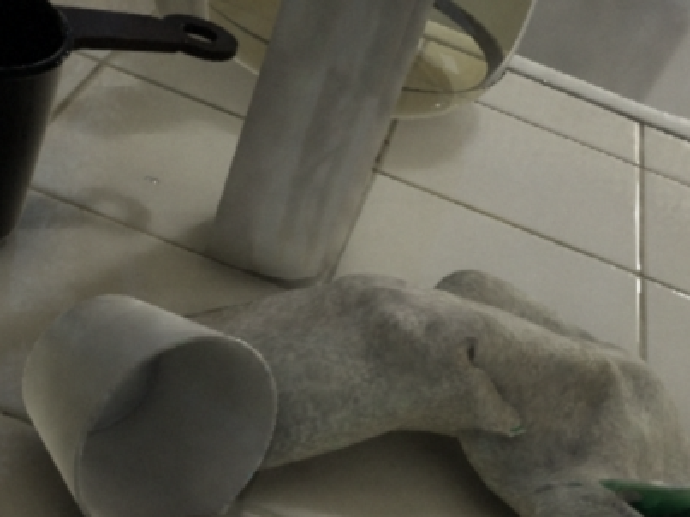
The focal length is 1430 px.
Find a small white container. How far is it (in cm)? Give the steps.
Location: (175, 370)
Opposite edges: (96, 296), (215, 513)
Size in pixels = √((215 - 96)² + (513 - 296)²) = 247 px
True size ≈ 6.0 cm
Distance = focal length × true size / size in pixels = 1430 × 6.0 / 247 = 34.7 cm
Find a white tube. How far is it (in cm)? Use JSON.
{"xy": [309, 189], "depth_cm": 44.0}
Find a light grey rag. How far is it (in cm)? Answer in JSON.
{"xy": [362, 346], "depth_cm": 37.4}
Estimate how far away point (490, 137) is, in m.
0.614
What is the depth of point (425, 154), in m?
0.577
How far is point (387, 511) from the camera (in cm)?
38.1
